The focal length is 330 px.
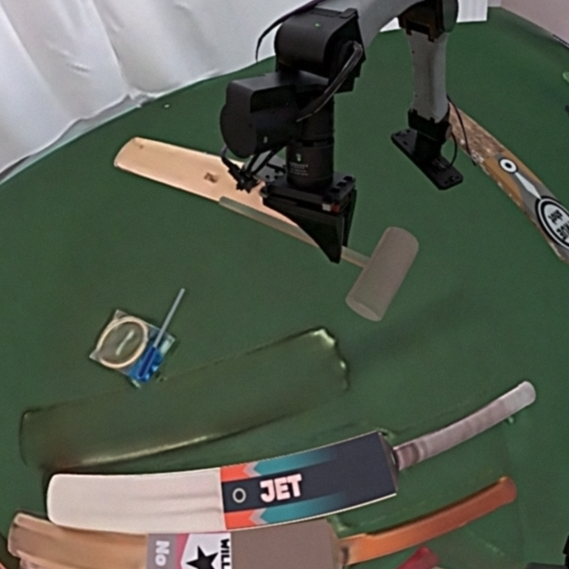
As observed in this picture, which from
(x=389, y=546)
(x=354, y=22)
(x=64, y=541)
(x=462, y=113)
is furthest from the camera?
(x=462, y=113)

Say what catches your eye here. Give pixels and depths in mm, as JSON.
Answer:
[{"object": "mallet", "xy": [368, 293], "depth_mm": 372}]

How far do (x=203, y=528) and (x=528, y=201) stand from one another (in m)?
0.823

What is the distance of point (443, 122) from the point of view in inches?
21.45

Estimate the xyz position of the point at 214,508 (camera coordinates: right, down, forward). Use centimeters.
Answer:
(-8.6, 31.5, 38.3)

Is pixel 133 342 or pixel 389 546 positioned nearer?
pixel 389 546

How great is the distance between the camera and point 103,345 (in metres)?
0.559

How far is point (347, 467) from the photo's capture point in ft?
1.312

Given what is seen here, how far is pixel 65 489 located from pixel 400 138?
0.994 meters

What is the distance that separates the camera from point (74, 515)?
37.3 centimetres

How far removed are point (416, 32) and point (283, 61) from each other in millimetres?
264

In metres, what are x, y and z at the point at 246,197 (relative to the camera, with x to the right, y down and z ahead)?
(-0.076, -0.179, 0.659)

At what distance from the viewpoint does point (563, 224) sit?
1.707 feet

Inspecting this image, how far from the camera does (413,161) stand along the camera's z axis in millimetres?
683

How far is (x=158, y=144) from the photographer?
0.789 m

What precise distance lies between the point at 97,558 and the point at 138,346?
0.392 m

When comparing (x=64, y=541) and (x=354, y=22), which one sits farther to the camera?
(x=64, y=541)

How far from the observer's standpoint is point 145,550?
1.165ft
